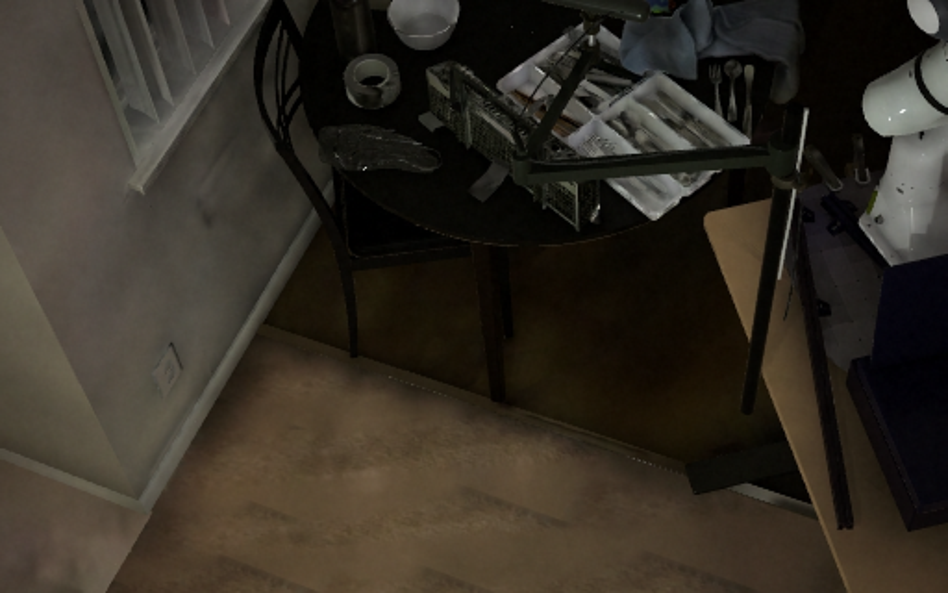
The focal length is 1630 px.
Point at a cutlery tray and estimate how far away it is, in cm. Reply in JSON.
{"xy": [593, 119], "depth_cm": 348.9}
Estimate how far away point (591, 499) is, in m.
3.836
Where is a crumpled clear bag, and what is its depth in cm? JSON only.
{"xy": [343, 145], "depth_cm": 350.3}
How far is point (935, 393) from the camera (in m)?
2.713
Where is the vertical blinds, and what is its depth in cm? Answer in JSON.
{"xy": [139, 50], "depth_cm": 336.2}
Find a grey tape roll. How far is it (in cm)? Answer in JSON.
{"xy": [374, 93], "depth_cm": 356.2}
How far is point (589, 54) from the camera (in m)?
2.520
